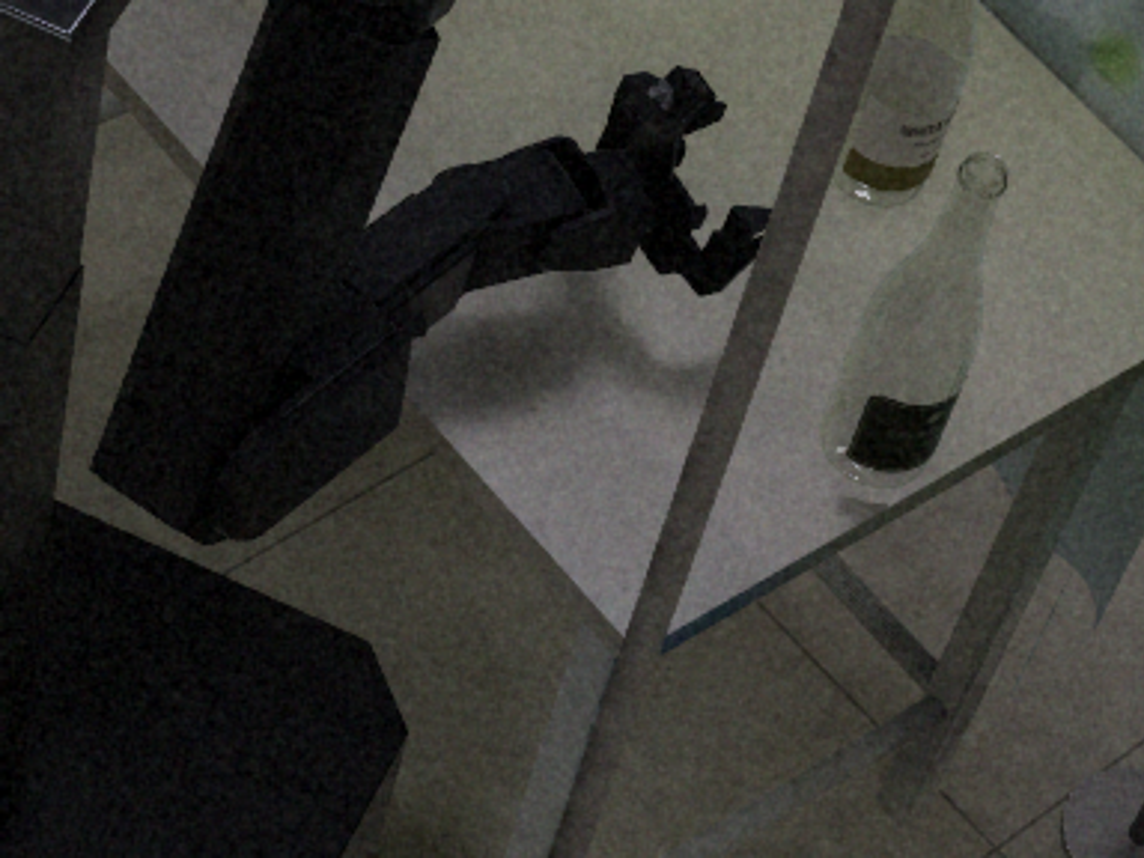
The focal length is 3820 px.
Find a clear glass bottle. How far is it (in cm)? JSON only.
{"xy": [936, 353], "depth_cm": 243.8}
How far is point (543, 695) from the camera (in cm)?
329.0
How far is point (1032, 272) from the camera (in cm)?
270.3
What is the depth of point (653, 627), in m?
2.106
